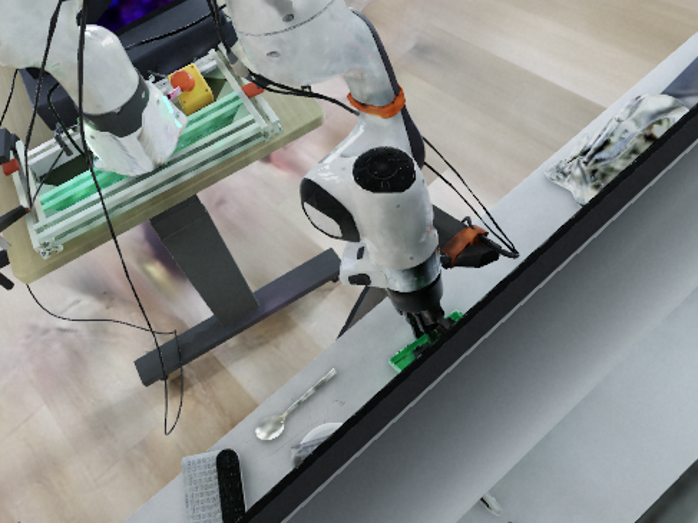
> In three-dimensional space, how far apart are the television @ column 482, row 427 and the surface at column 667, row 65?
1.054 m
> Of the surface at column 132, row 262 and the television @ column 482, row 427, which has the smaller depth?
the television @ column 482, row 427
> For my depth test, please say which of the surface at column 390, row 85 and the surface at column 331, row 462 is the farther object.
the surface at column 390, row 85
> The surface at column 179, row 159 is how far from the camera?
1.035 m
